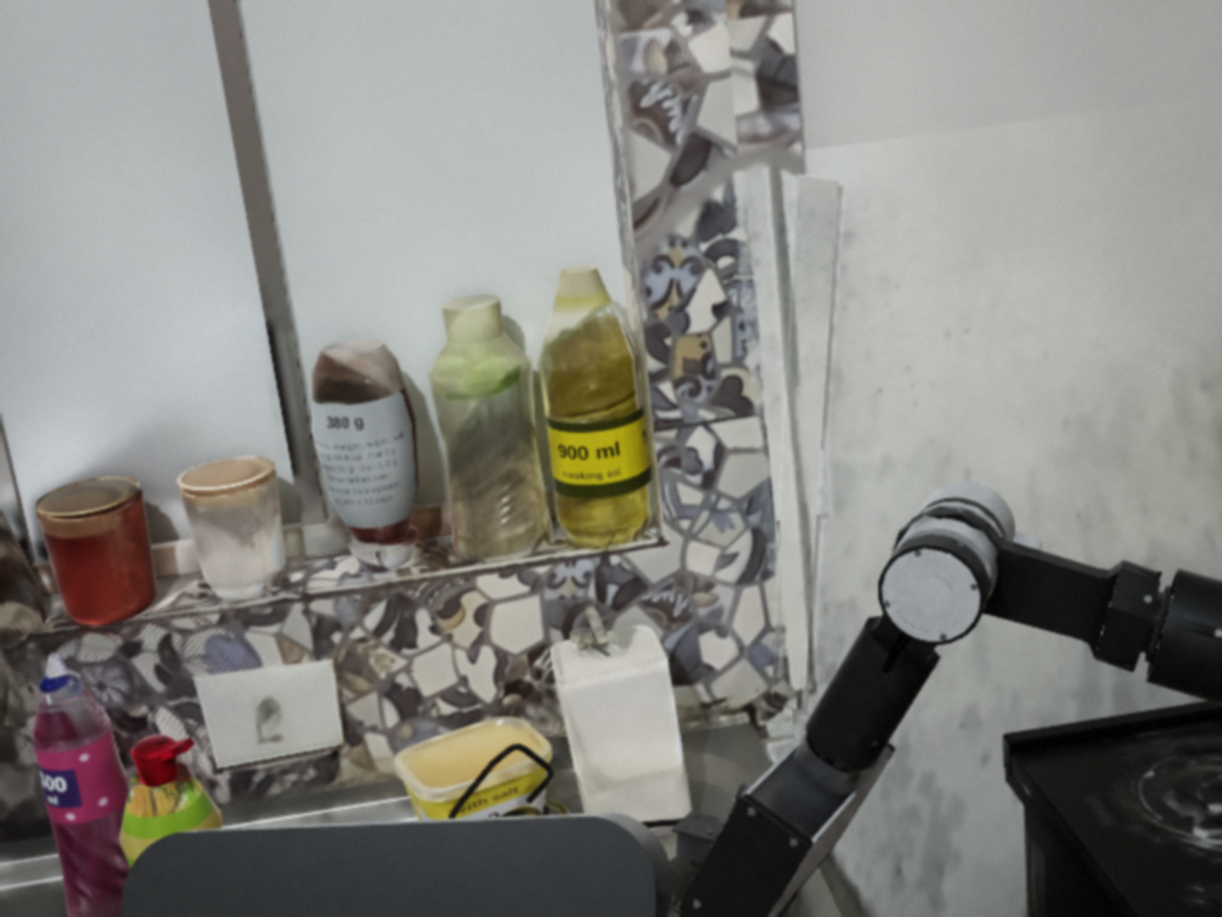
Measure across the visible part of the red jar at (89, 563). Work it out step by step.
Physical size: about 8.1 cm
Edges: (52, 571), (152, 551)
Size in the image = sqrt((152 - 52)^2 + (571 - 551)^2) = 102 px
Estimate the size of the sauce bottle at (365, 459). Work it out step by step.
Physical size: about 19.8 cm
Edges: (358, 339), (373, 569)
Size in the image = sqrt((373 - 358)^2 + (569 - 339)^2) = 230 px
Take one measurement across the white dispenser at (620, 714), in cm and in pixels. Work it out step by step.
Physical size: about 9.1 cm
Edges: (564, 723), (674, 706)
Size in the image = sqrt((674 - 564)^2 + (723 - 706)^2) = 111 px
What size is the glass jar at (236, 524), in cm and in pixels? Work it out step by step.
Physical size: about 11.9 cm
Edges: (223, 458), (250, 595)
Size in the image = sqrt((250 - 223)^2 + (595 - 458)^2) = 140 px
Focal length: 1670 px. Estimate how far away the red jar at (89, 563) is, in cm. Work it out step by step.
Depth = focal length * physical size / size in the image = 1670 * 8.1 / 102 = 132.6 cm
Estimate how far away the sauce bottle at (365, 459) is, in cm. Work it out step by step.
Depth = focal length * physical size / size in the image = 1670 * 19.8 / 230 = 143.8 cm
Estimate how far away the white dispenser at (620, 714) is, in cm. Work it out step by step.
Depth = focal length * physical size / size in the image = 1670 * 9.1 / 111 = 136.9 cm
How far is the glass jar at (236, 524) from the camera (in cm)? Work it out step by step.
Depth = focal length * physical size / size in the image = 1670 * 11.9 / 140 = 141.9 cm
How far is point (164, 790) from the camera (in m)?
1.081
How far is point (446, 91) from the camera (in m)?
1.389
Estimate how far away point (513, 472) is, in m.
1.412
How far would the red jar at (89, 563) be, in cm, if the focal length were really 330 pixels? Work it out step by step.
Depth = focal length * physical size / size in the image = 330 * 8.1 / 102 = 26.2 cm
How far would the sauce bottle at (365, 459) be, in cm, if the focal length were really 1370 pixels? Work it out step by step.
Depth = focal length * physical size / size in the image = 1370 * 19.8 / 230 = 117.9 cm
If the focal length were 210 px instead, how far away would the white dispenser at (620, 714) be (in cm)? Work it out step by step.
Depth = focal length * physical size / size in the image = 210 * 9.1 / 111 = 17.2 cm
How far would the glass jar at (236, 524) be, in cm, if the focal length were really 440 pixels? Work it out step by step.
Depth = focal length * physical size / size in the image = 440 * 11.9 / 140 = 37.4 cm
